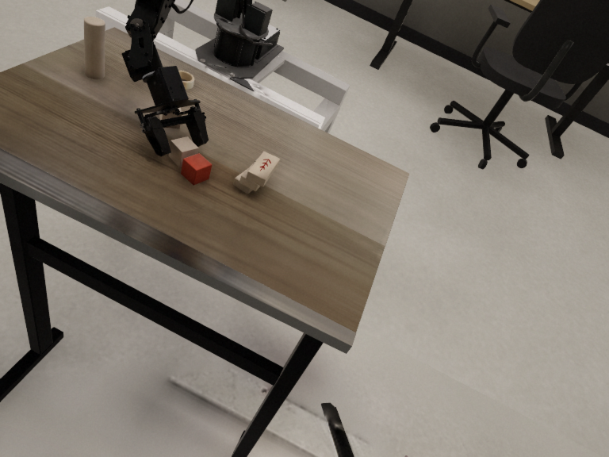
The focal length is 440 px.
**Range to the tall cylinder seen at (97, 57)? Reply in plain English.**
It's 69.7 cm away.

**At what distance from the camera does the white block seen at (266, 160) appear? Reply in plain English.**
It's 64.3 cm away.

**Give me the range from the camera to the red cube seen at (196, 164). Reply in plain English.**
The red cube seen at (196, 164) sits about 61.0 cm away.

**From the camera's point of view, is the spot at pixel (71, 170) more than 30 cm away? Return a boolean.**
True

